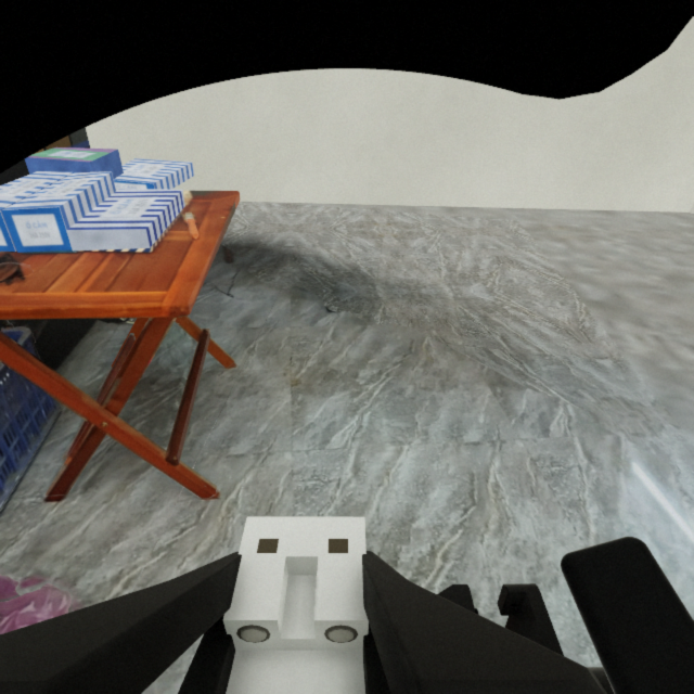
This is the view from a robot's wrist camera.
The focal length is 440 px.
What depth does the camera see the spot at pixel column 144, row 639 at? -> 6.1 centimetres
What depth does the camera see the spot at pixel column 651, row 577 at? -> 10.9 centimetres
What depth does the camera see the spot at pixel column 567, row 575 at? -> 11.9 centimetres
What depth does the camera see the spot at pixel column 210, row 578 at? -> 8.6 centimetres
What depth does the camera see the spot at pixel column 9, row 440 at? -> 99.0 centimetres
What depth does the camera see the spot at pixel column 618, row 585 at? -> 11.1 centimetres
